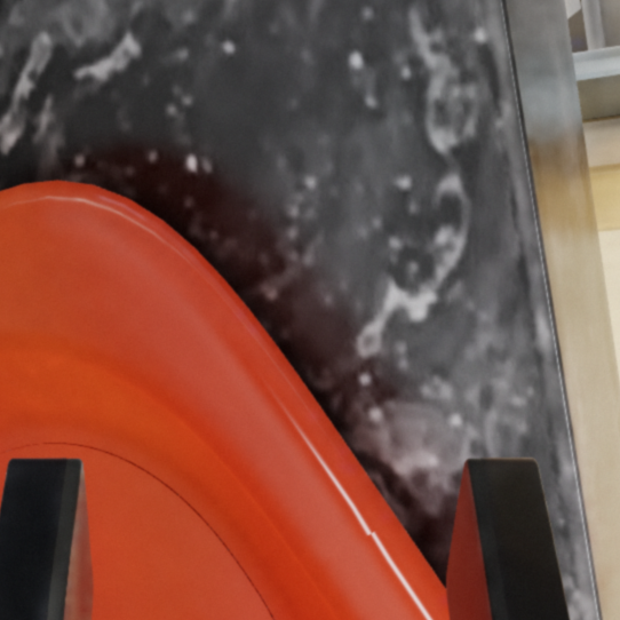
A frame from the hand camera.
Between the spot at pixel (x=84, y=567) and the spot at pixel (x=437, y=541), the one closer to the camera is the spot at pixel (x=84, y=567).
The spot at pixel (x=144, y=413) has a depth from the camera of 220 mm.
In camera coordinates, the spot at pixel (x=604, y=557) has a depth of 218 mm.
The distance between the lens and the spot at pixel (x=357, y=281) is 208 mm.
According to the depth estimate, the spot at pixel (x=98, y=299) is 205 mm from the camera.
